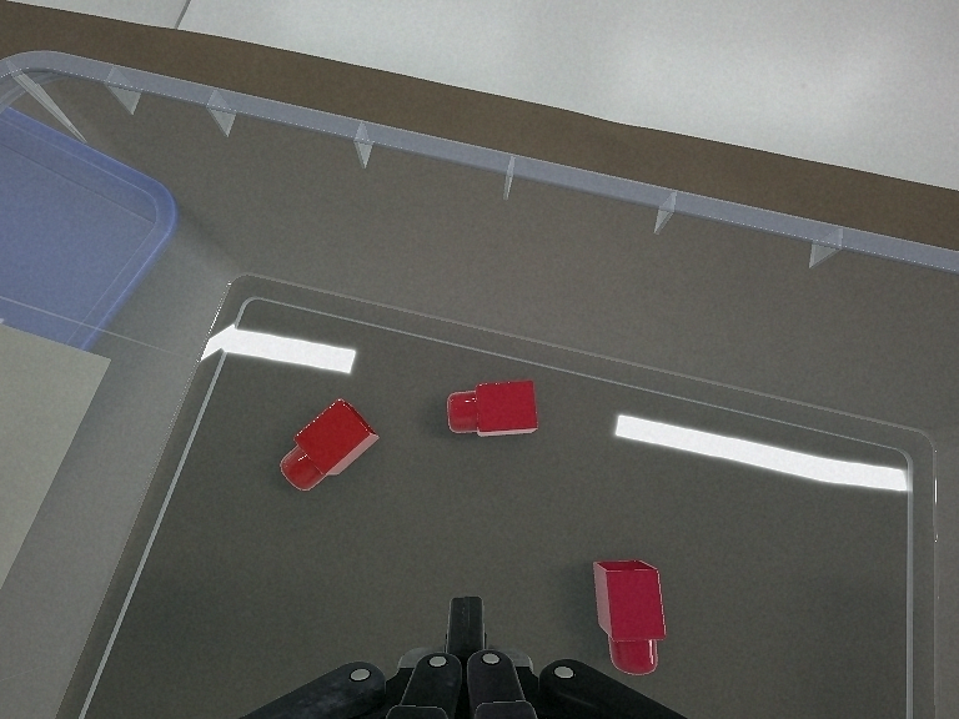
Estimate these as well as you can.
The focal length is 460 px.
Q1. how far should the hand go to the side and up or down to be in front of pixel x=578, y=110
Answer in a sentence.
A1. Slide 3.6 inches right and 12.9 inches up.

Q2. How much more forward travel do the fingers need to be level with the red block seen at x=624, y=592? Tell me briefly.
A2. Still 4.5 inches.

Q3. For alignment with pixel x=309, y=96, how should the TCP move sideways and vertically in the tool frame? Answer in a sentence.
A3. Move 5.6 inches left and 13.1 inches up to align with pixel x=309, y=96.

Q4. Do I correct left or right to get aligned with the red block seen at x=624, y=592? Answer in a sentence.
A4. Pretty sure it's right.

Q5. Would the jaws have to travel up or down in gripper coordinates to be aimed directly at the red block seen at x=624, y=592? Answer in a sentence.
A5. To aim directly at the red block seen at x=624, y=592, the end effector must shift, in its own frame, down.

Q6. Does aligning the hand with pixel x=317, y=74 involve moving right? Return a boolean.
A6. False

